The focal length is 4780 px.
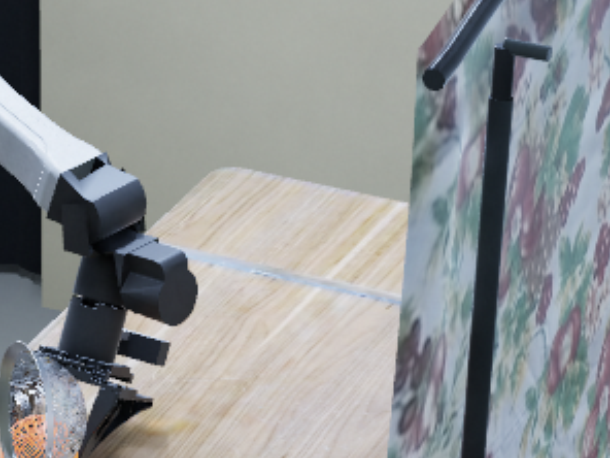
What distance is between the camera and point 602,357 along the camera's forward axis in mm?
4191

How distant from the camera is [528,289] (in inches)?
153.86

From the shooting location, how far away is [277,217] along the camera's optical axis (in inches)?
203.06

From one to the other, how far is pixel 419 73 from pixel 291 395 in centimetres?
135.7

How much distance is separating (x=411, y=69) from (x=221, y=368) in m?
1.659

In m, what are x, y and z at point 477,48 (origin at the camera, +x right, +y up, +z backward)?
(0.130, 0.137, -3.618)

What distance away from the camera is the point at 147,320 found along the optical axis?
4937 millimetres

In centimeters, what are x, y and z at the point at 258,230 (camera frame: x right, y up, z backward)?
(-5.0, -0.1, -513.0)

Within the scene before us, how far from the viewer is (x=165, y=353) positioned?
15.434 ft

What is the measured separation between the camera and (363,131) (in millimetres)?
6520

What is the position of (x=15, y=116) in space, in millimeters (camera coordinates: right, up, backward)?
(-280, 109, -4626)

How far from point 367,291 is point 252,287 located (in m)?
0.121

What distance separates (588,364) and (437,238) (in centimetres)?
61.4

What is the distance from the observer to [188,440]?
4.711 meters

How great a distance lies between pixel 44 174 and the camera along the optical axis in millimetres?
4594

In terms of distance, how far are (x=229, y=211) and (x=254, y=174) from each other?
97 millimetres

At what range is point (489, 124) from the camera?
353.8 centimetres

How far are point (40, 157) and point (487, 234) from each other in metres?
1.105
